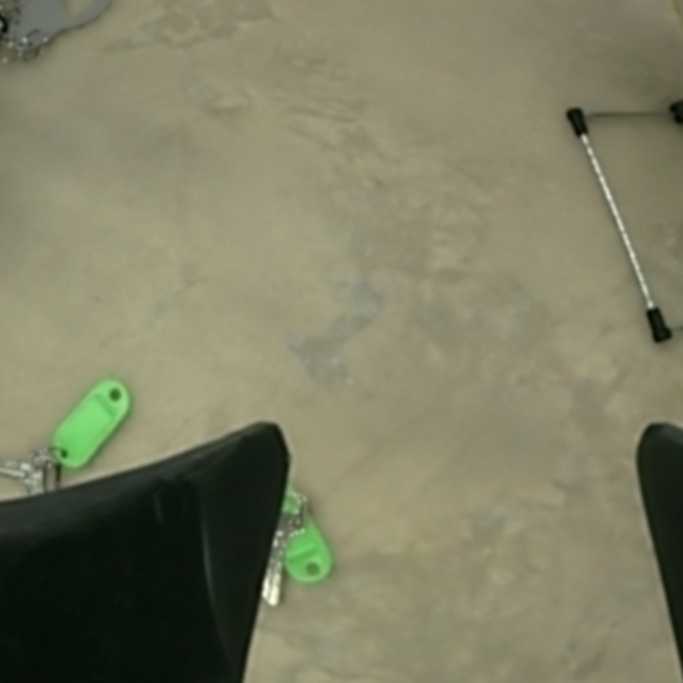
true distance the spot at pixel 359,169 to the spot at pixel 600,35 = 9 in
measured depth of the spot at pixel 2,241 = 11 in
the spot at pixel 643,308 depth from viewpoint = 11 in
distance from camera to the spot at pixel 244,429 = 4 in
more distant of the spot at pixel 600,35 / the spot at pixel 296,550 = The spot at pixel 600,35
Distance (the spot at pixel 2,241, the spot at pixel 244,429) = 10 in
